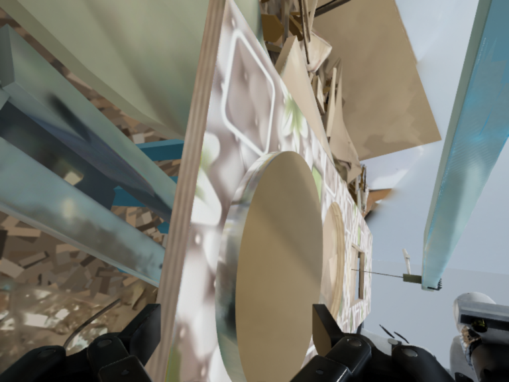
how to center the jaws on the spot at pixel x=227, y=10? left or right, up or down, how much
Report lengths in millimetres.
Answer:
left 12 millimeters; up 218 millimeters
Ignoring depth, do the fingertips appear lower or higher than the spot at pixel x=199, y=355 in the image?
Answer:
higher
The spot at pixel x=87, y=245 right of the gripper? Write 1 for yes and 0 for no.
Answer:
0
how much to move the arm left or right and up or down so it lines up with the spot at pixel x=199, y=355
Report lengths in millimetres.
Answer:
left 28 millimeters; down 40 millimeters
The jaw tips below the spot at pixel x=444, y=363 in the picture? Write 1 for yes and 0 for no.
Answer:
0
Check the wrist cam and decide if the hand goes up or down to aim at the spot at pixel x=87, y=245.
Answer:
up
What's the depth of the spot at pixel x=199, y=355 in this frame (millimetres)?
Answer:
about 182 millimeters
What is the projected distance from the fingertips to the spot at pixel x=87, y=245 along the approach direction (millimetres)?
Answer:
about 139 millimeters
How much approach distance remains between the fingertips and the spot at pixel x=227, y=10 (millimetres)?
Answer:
about 52 millimeters
